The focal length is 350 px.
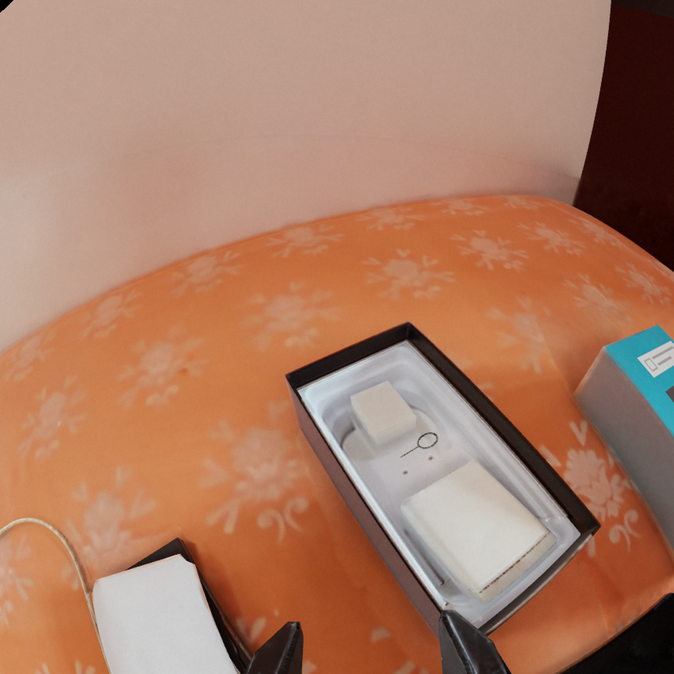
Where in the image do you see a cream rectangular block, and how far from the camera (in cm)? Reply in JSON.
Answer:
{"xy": [491, 554], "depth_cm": 14.0}

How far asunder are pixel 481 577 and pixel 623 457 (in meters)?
0.17

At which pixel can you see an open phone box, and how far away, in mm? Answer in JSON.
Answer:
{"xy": [343, 480], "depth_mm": 178}

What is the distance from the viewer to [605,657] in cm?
9.8

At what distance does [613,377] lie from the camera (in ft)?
0.67

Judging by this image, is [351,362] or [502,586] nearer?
[502,586]

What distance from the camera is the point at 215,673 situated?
4.65 inches

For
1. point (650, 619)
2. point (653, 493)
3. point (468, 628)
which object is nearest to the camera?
point (468, 628)

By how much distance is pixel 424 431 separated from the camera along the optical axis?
8.47 inches

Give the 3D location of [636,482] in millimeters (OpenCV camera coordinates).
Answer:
(231, 105, 182)

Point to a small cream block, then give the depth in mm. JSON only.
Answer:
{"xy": [381, 418], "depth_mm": 205}

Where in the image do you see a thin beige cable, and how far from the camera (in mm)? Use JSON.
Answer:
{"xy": [85, 592], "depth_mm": 157}

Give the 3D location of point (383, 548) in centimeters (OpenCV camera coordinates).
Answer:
(2.3, 10.9, 15.9)

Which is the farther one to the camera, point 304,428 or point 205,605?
point 304,428

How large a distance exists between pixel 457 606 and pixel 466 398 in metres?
0.12

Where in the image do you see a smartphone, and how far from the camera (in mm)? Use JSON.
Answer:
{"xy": [635, 658], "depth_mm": 89}

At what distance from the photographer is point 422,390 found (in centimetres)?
23.8

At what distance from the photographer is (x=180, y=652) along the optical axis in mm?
125

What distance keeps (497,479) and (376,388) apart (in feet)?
0.32

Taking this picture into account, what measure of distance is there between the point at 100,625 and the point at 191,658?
7.0 cm

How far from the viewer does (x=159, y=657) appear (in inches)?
4.74

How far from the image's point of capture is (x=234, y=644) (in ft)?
0.45
